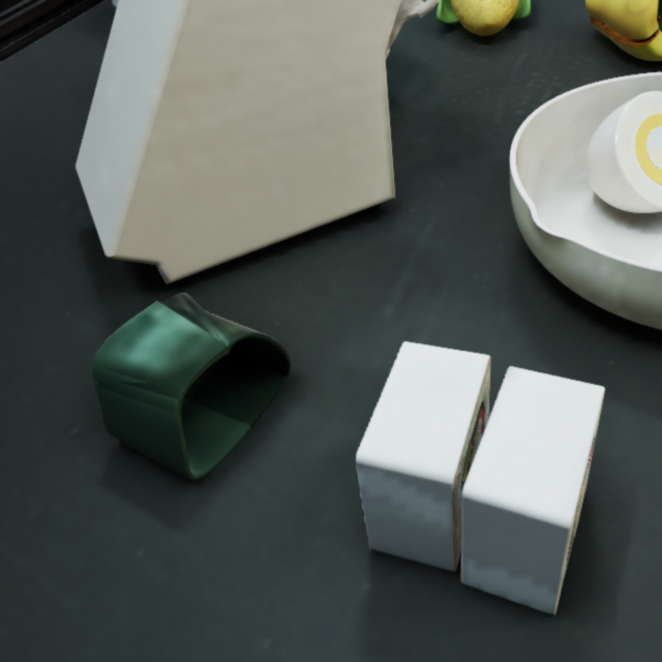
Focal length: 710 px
Of the pair the point at (x=177, y=503) and the point at (x=210, y=296), the one farther out is the point at (x=210, y=296).
The dark green curved band at (x=221, y=373) appears at a camera distance of 22 cm.
Along the camera's viewing axis, the point at (x=368, y=112) is 24 cm out.
